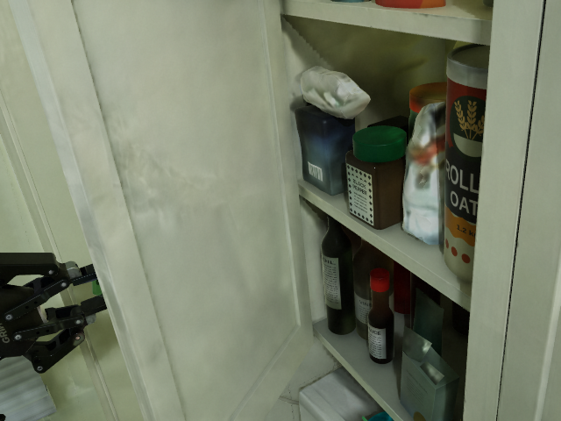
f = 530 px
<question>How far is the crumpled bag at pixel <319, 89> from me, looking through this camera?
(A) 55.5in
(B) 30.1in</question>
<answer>(B) 30.1in</answer>
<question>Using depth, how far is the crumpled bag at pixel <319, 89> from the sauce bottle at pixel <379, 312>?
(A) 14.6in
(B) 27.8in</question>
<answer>(A) 14.6in</answer>
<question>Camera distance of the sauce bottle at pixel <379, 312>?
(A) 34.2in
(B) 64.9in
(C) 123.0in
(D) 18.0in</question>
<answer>(A) 34.2in</answer>
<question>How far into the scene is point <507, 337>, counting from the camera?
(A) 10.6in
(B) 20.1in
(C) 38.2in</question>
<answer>(B) 20.1in</answer>
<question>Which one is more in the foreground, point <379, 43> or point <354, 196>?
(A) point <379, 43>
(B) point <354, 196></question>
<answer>(B) point <354, 196></answer>
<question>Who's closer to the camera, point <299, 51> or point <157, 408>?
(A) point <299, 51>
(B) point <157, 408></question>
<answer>(B) point <157, 408></answer>
